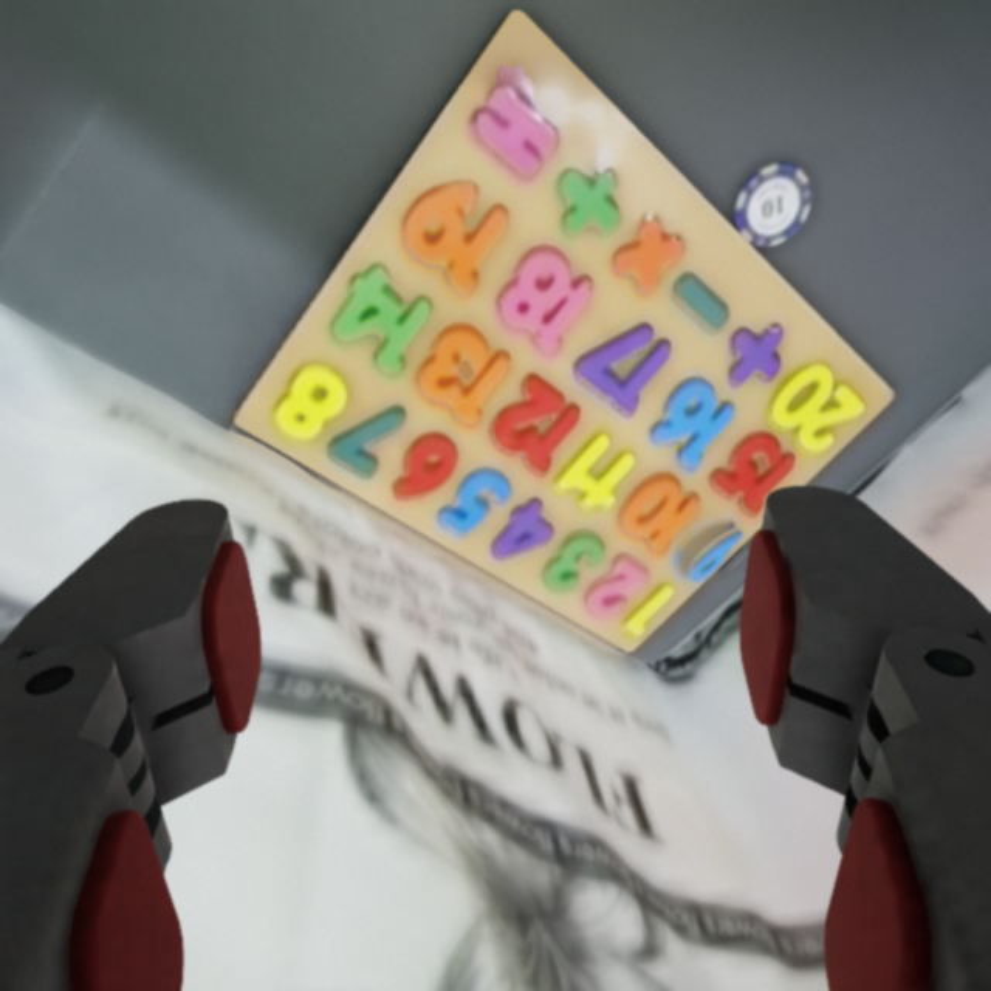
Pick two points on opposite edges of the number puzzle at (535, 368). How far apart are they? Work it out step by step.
Physical size ≈ 23.0 cm
Opposite edges: (387, 513), (707, 200)
Size in pixels = √((707 - 387)² + (513 - 200)²) = 448 px
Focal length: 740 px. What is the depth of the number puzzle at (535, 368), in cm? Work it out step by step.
Depth = focal length × physical size / size in pixels = 740 × 23.0 / 448 = 38.0 cm
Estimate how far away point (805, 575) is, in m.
0.122
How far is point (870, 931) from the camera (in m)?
0.080
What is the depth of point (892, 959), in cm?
7.3
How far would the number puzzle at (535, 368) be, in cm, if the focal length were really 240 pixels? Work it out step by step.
Depth = focal length × physical size / size in pixels = 240 × 23.0 / 448 = 12.3 cm
